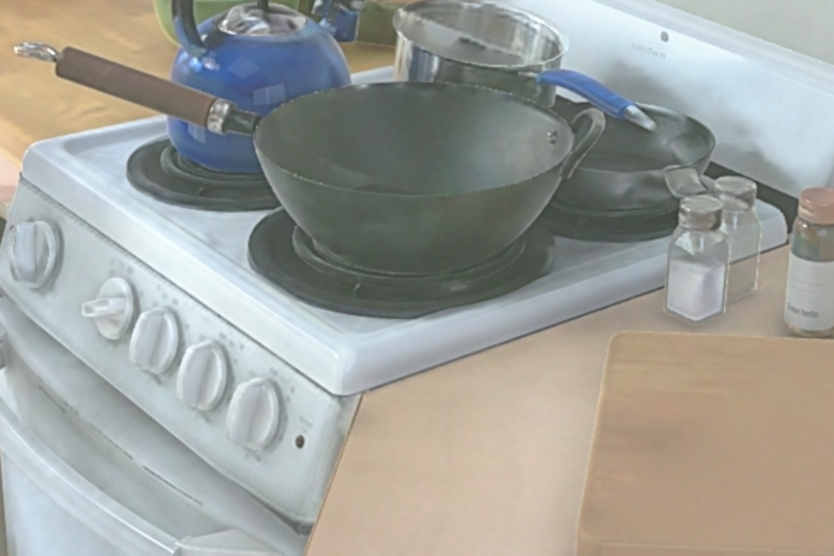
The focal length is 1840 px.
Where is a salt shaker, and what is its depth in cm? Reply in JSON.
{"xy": [695, 236], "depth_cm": 136.3}
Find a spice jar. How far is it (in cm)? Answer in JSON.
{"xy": [816, 252], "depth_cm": 134.4}
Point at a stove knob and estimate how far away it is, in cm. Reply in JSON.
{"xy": [27, 261], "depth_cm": 153.1}
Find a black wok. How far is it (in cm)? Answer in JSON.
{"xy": [363, 171], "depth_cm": 148.0}
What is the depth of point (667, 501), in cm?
109.4
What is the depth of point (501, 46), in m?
1.69
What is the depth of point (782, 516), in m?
1.08
